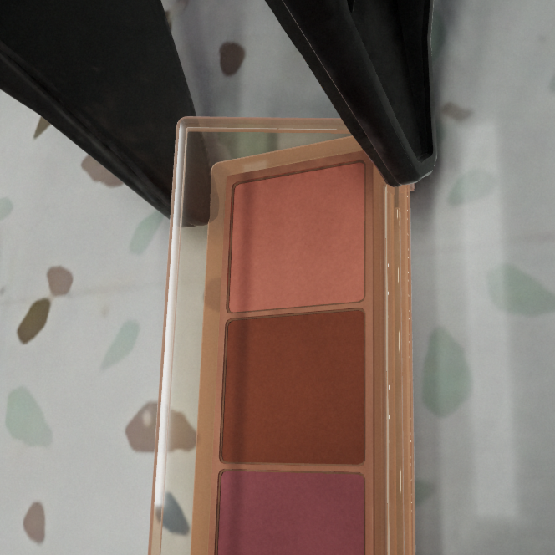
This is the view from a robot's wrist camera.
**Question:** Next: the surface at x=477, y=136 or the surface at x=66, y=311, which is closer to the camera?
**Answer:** the surface at x=477, y=136

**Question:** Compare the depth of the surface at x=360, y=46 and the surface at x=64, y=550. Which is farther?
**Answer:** the surface at x=64, y=550

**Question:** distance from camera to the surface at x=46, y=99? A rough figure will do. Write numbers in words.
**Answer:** six inches

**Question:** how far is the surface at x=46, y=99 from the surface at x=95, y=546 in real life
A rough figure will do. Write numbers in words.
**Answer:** four inches

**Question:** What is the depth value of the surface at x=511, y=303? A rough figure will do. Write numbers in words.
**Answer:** five inches

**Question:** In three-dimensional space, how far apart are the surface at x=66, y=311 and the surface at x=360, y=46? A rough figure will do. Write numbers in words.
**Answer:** four inches

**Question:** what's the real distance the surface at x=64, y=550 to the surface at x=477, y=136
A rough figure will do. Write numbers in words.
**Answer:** five inches

